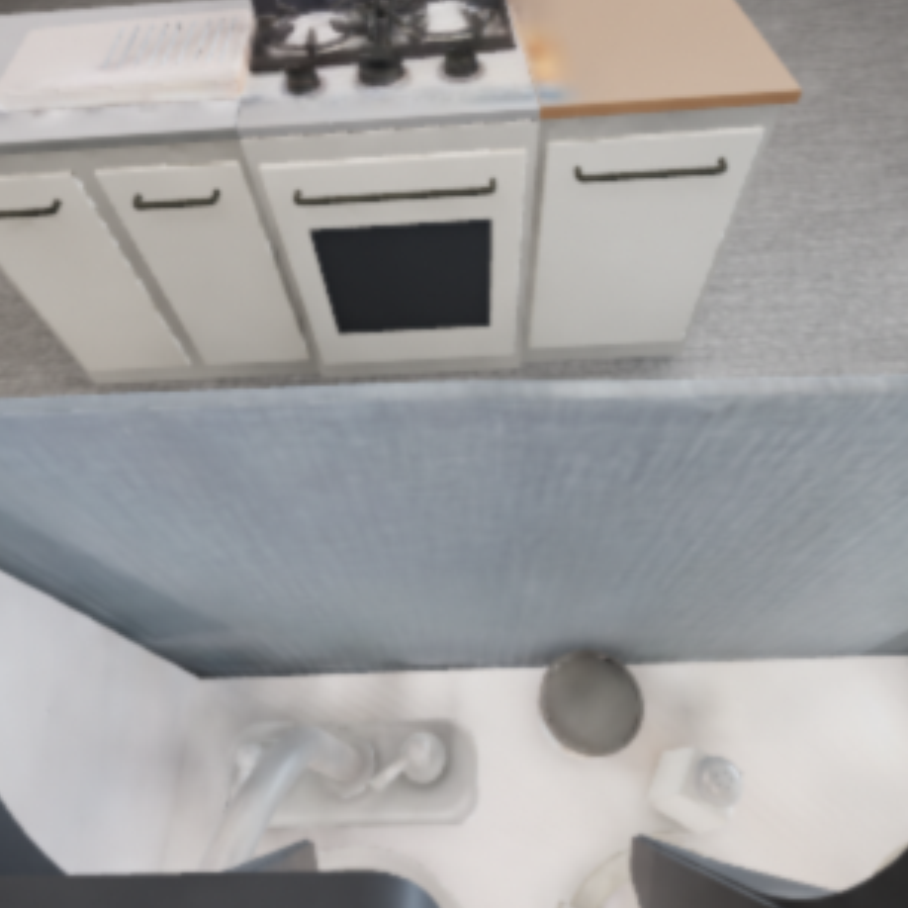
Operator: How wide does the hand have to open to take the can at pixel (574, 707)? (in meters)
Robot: 0.065 meters
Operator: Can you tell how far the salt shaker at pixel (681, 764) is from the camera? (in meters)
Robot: 0.340 meters
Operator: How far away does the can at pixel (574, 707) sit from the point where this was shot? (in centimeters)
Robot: 37.1 centimeters
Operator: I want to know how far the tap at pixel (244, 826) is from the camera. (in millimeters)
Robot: 238 millimeters
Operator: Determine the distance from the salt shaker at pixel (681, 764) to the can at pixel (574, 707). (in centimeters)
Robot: 6.5 centimeters
